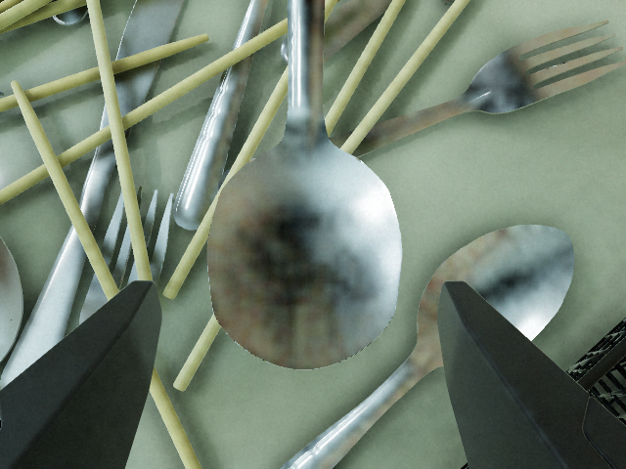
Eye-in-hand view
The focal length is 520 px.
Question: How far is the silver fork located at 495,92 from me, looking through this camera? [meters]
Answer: 0.211

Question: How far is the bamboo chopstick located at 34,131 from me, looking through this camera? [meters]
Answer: 0.204

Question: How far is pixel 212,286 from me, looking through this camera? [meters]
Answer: 0.111

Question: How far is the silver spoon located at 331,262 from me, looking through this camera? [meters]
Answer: 0.119

